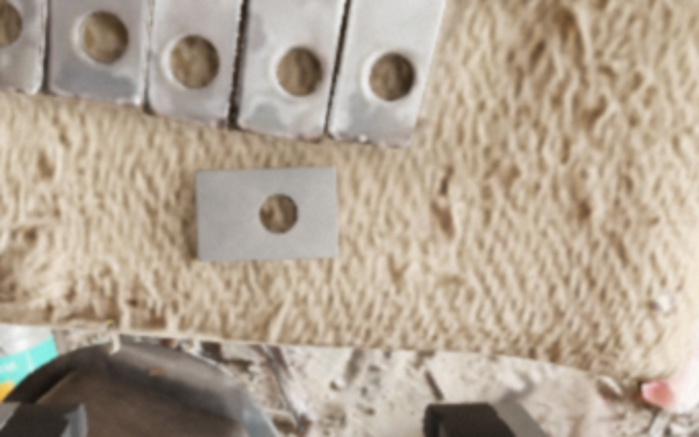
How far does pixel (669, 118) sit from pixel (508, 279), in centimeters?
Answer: 6 centimeters
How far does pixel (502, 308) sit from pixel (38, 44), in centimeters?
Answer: 14 centimeters
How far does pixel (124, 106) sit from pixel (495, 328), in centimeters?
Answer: 12 centimeters
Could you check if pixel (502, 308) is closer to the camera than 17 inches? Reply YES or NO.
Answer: YES
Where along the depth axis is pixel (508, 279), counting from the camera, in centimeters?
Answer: 23 centimeters
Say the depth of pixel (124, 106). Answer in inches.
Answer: 8 inches
